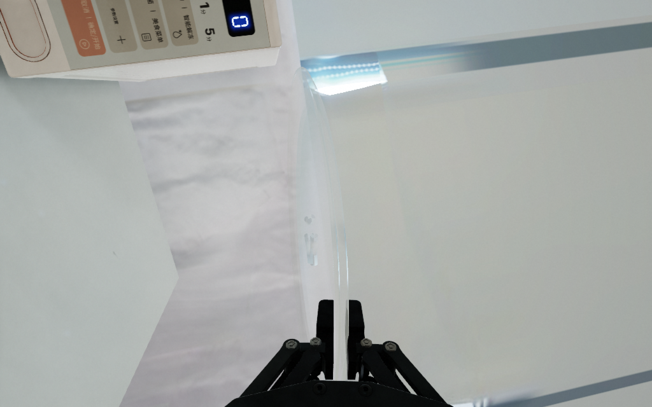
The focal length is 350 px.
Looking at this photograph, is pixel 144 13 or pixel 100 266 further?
pixel 100 266

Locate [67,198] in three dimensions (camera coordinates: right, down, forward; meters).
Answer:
(-0.287, -0.006, 0.385)

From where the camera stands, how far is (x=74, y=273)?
1.229ft

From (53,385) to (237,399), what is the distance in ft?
1.022

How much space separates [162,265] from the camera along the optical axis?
0.617 meters

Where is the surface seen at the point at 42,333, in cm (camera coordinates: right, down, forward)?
(-25.9, 11.9, 31.7)

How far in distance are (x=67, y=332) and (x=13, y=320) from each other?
2.72 inches

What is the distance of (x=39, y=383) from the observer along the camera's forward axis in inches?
11.94

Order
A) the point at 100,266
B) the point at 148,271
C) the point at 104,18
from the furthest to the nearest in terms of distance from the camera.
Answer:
the point at 148,271 > the point at 100,266 > the point at 104,18

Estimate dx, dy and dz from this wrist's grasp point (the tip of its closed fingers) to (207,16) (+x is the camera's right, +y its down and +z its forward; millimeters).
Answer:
(-115, -227, 132)

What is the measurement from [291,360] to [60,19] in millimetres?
349

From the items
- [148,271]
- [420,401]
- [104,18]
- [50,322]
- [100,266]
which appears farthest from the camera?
[148,271]

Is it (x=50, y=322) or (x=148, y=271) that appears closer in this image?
(x=50, y=322)

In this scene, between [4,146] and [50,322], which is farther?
[50,322]

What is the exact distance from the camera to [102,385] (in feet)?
1.283

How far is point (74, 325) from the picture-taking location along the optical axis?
36.1 centimetres

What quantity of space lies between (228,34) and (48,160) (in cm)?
23.3

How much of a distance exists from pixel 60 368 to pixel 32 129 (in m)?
0.236

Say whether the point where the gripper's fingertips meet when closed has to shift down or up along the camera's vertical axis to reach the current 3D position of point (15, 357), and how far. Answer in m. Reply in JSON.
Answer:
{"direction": "down", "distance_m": 0.070}

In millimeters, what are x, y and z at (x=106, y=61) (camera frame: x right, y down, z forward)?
(-201, -130, 316)

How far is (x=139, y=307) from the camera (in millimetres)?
509

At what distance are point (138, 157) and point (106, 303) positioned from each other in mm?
267

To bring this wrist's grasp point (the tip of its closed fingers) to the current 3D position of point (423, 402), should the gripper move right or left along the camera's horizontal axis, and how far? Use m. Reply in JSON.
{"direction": "right", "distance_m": 0.028}

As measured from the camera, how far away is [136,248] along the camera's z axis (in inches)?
20.84

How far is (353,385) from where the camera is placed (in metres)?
0.128

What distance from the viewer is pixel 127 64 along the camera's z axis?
12.63 inches

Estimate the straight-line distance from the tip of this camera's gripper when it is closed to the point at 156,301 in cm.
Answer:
49.2
